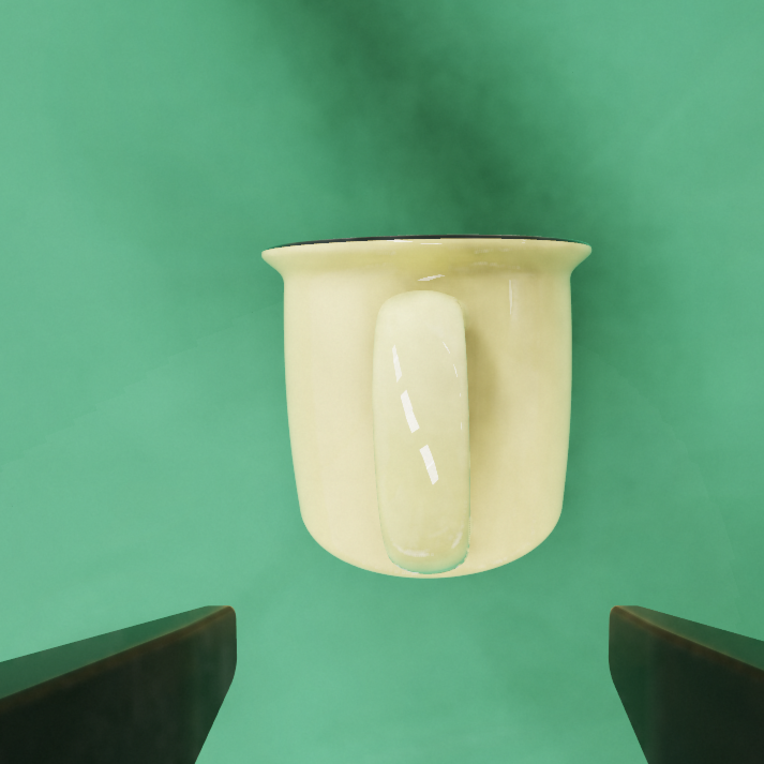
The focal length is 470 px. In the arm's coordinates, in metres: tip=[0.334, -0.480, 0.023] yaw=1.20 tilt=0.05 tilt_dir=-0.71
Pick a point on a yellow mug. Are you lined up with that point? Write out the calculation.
Yellow mug: at (425, 327)
Where the gripper would land: (425, 570)
Error right in the image ≈ 0.000 m
Error up in the image ≈ 0.044 m
Image right, in the arm's axes = (cos(yaw), sin(yaw)) = (cos(1.20), sin(1.20)) = (0.362, 0.932)
Image up, in the arm's axes = (-sin(yaw), cos(yaw)) = (-0.932, 0.362)
Move = error right * image right + error up * image up = 0.000 * (0.362, 0.932) + 0.044 * (-0.932, 0.362) = (-0.041, 0.016) m
Target = tip + move = (0.334, -0.480) + (-0.041, 0.016) = (0.293, -0.464) m
Length of the move = sqrt((-0.041)^2 + 0.016^2) = 0.044 m
Lined up (within 0.02 m)? 0.044 >= 0.02, so no
